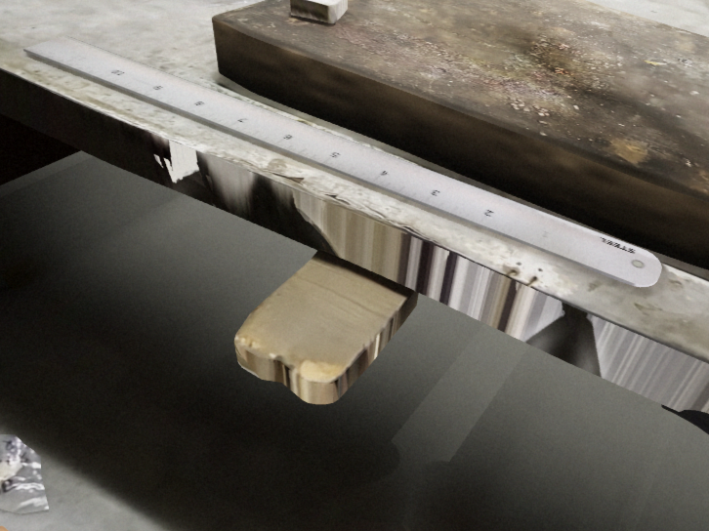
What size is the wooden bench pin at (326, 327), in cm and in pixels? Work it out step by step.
True size: about 5.0 cm
Opposite edges: (277, 288), (371, 363)
Size in the image = sqrt((371 - 277)^2 + (363 - 288)^2) = 120 px
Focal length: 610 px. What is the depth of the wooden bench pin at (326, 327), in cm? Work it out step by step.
Distance from the camera = focal length * true size / size in the image = 610 * 5.0 / 120 = 25.4 cm
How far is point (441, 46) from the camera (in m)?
0.32
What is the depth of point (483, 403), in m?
0.47
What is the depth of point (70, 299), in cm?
49.5
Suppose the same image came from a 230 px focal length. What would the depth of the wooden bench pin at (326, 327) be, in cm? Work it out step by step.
Distance from the camera = focal length * true size / size in the image = 230 * 5.0 / 120 = 9.6 cm
